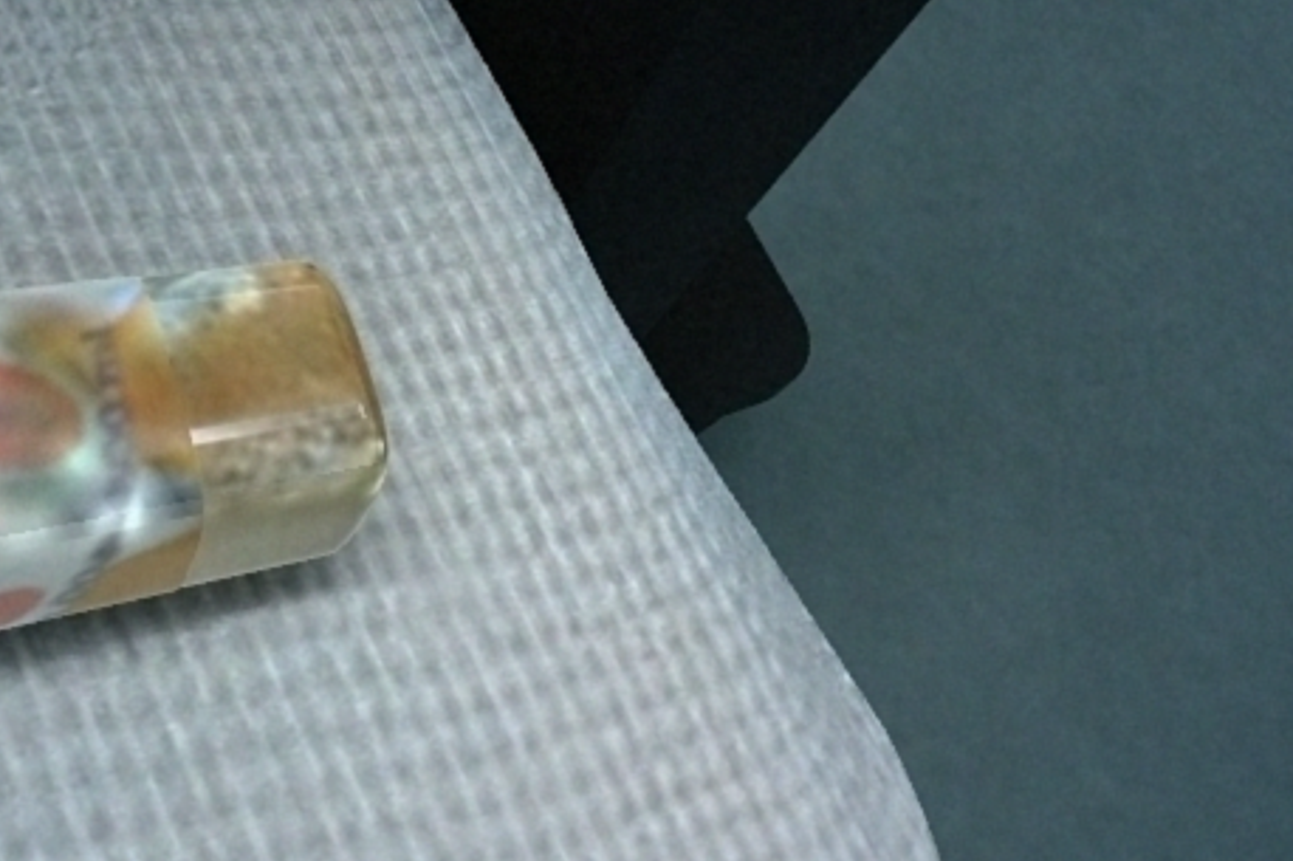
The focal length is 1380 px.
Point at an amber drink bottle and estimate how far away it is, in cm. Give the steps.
Pixel: (156, 453)
Edges: (41, 285), (75, 612)
Size in pixels = √((75 − 41)² + (612 − 285)²) = 329 px
Real size ≈ 6.6 cm
Depth = focal length × real size ÷ size in pixels = 1380 × 6.6 ÷ 329 = 27.7 cm
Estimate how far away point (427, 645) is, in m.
0.330
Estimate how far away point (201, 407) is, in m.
0.270
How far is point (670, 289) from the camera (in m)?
0.784
